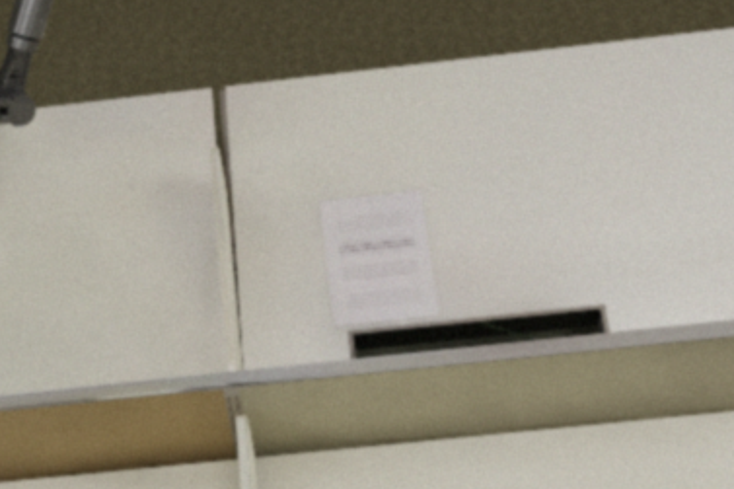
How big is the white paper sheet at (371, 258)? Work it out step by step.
True span ≈ 21.0 cm
Endpoints: (327, 264), (430, 252)
Span in the image = √((430 − 327)² + (264 − 252)²) = 104 px
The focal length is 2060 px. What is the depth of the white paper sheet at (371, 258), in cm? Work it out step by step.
Distance = focal length × true span / span in the image = 2060 × 21.0 / 104 = 416.0 cm
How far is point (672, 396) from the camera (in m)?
3.916
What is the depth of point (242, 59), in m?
5.557
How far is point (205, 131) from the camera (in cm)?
443.6
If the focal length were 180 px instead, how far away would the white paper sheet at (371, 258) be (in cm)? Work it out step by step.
Distance = focal length × true span / span in the image = 180 × 21.0 / 104 = 36.3 cm
